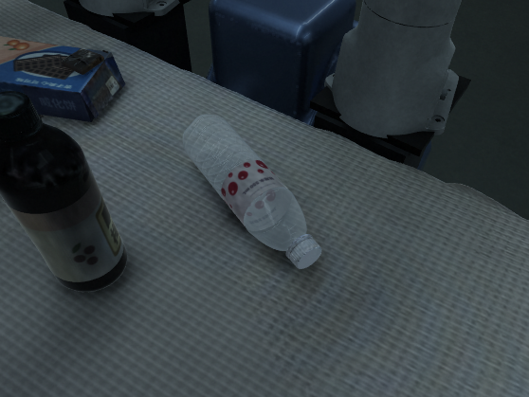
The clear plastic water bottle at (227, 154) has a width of 6.0 cm.
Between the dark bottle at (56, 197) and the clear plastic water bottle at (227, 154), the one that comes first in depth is the dark bottle.
